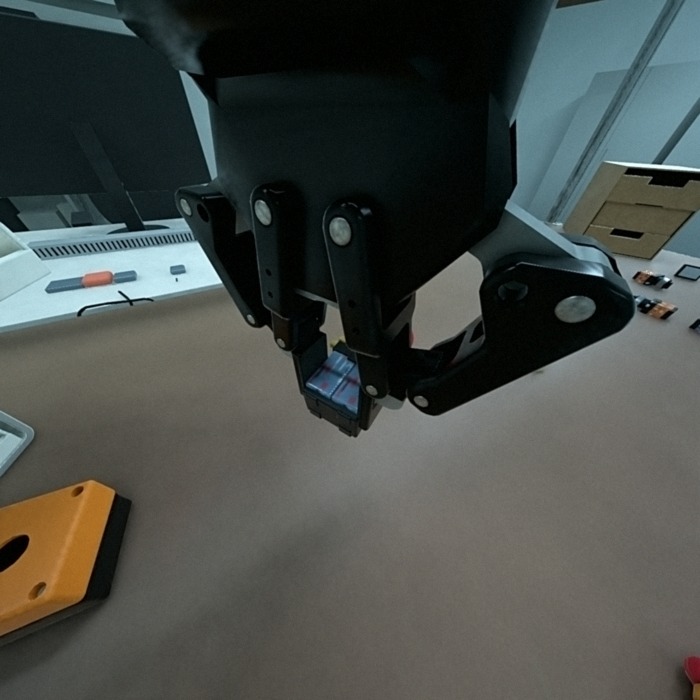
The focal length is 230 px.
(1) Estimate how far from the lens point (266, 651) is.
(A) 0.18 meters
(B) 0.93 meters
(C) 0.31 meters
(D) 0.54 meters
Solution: A
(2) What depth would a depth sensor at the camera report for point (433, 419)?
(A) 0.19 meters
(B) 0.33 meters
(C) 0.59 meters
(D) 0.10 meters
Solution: B
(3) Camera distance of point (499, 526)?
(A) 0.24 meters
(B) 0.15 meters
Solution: A
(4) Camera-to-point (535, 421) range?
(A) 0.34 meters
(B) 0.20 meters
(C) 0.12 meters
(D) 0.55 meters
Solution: A
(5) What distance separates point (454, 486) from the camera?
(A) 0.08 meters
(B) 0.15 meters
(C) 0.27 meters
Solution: C
